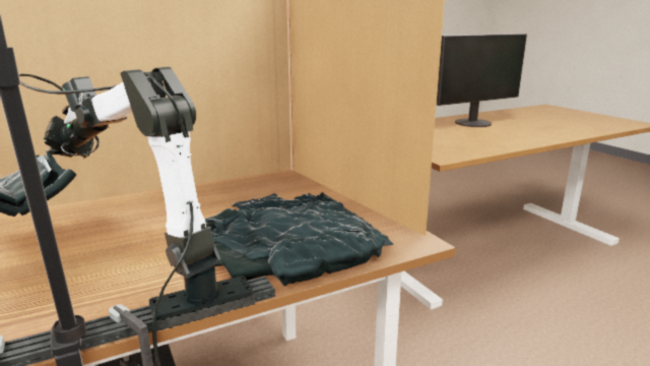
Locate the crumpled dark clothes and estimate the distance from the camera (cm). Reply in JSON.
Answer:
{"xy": [302, 255], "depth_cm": 107.3}

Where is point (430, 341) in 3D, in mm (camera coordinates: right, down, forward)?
(451, 677, 2009)

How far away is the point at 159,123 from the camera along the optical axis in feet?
2.72

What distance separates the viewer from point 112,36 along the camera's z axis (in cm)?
143.4

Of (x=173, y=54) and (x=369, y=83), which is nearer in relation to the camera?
(x=369, y=83)

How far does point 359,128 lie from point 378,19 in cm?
32.5

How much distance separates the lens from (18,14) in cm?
131.4

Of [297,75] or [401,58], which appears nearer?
[401,58]

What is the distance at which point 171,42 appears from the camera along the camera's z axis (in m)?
1.51

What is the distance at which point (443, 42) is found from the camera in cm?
234.1

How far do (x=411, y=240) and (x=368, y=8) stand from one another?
65.2 centimetres

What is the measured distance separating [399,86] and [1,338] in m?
1.03

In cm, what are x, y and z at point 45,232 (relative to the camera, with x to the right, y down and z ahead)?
(-44.1, 7.8, 73.8)

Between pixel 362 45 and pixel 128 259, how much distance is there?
2.823 feet

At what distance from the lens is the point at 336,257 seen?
1.08 m

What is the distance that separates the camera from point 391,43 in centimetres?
125.7

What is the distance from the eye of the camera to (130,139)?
1.55 m

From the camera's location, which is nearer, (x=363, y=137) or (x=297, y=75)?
(x=363, y=137)
